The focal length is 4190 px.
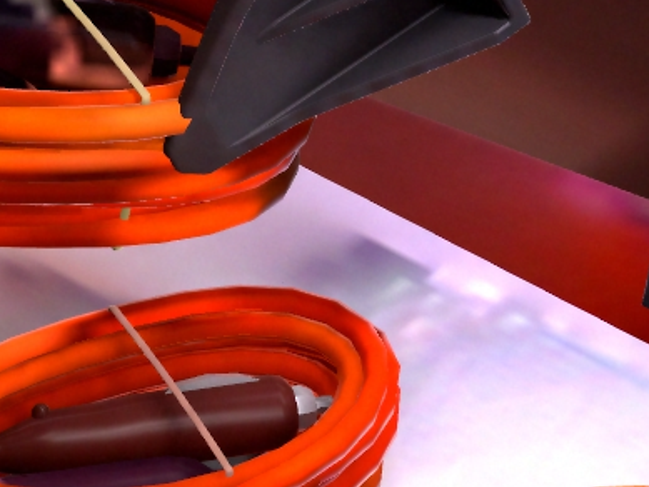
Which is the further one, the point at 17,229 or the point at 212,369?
the point at 212,369

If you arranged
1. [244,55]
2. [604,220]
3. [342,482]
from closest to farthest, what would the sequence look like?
1. [244,55]
2. [342,482]
3. [604,220]

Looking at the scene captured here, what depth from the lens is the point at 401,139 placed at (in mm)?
1711

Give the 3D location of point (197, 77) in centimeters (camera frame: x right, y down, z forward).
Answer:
(-2.6, -3.5, 87.1)

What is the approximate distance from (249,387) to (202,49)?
0.723 ft

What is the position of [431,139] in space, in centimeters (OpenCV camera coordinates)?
(4.4, -4.3, 171.2)

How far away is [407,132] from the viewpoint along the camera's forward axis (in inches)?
67.49

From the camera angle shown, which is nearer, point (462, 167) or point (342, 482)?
point (342, 482)

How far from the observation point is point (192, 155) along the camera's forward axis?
88.2cm

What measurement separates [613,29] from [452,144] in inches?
34.03

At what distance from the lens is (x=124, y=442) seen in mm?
1064

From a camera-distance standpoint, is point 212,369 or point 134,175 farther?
point 212,369

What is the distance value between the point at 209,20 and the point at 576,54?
1679mm

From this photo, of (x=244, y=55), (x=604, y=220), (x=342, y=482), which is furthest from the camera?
(x=604, y=220)

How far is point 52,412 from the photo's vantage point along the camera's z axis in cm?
106.5

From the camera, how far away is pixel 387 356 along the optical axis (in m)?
1.09

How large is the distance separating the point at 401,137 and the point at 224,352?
61.9cm

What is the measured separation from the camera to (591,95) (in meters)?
2.51

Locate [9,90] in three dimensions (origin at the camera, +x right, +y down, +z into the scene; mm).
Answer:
(-66, -32, 869)

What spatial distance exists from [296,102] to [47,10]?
0.190ft

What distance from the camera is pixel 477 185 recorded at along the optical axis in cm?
169.1

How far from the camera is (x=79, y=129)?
86.8 cm

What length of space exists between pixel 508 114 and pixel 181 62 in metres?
1.59
